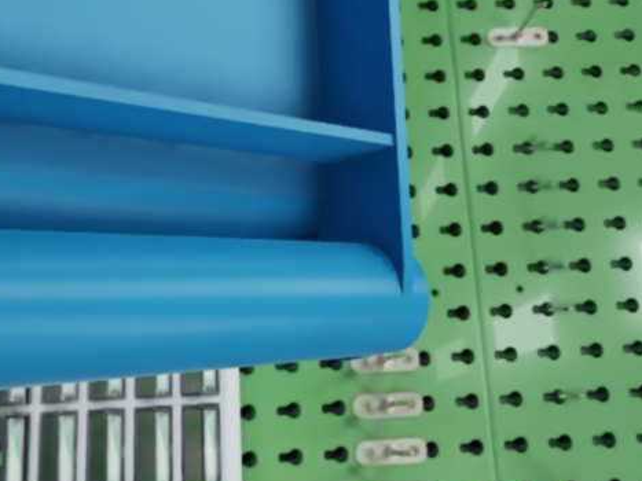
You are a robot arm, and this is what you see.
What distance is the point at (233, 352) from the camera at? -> 10.8 centimeters
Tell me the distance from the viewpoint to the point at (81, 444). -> 63.8 centimeters
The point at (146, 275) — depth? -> 9.8 centimeters
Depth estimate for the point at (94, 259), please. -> 9.5 centimeters
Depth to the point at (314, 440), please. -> 79.3 centimeters
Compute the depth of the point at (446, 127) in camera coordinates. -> 89.3 centimeters
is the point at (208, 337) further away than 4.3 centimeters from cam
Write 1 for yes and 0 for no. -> 1
